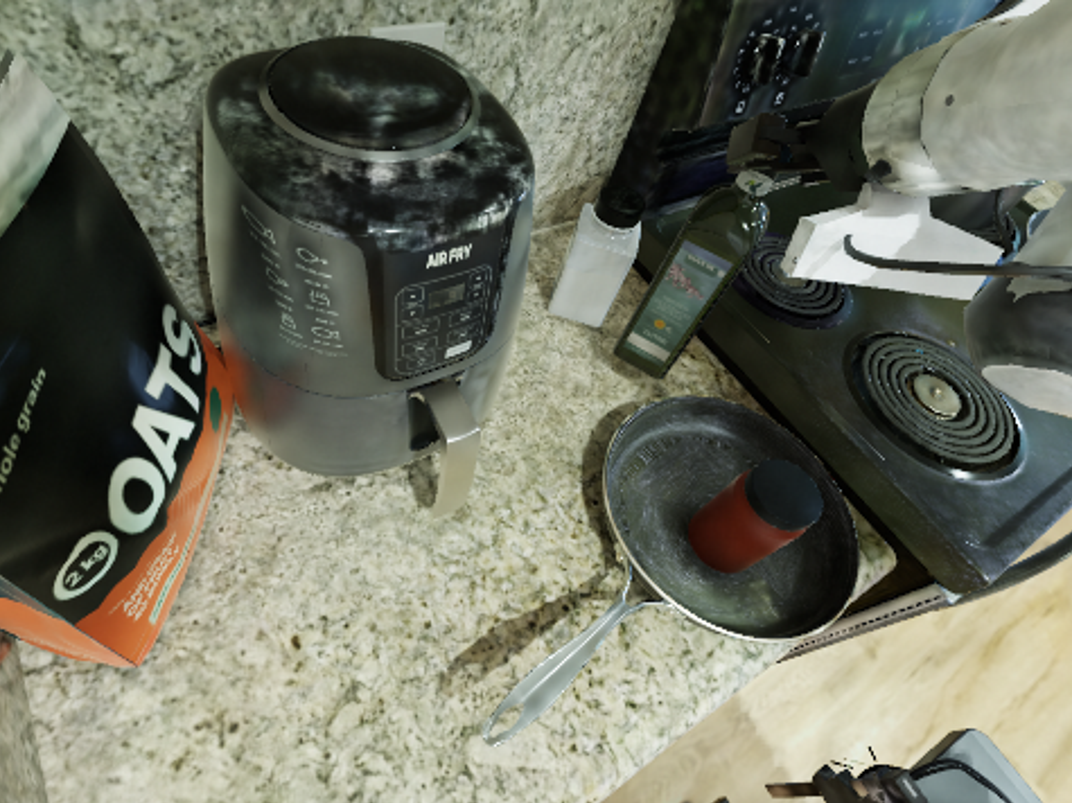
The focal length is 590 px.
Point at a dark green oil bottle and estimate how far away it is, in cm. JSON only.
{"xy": [741, 219], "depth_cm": 56.3}
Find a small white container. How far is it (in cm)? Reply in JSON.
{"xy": [592, 249], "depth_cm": 67.9}
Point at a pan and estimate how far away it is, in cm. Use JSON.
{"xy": [639, 492], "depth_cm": 64.5}
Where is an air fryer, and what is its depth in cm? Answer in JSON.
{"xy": [382, 422], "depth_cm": 49.3}
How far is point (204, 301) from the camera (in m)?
0.66
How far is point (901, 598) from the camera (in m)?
0.68
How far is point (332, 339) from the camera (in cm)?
40.8
